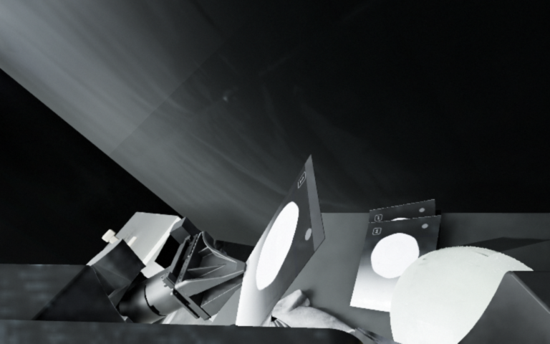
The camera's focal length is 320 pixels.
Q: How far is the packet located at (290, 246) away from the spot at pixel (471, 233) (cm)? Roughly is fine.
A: 40 cm
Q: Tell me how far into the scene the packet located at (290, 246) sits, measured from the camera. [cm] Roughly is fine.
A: It's roughly 25 cm from the lens.
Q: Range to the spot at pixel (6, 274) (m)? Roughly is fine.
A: Maybe 0.05 m.
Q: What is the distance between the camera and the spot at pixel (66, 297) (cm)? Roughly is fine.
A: Roughly 4 cm from the viewpoint.
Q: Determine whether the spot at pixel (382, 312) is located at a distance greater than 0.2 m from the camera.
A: Yes.
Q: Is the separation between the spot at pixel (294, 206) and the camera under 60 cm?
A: Yes.
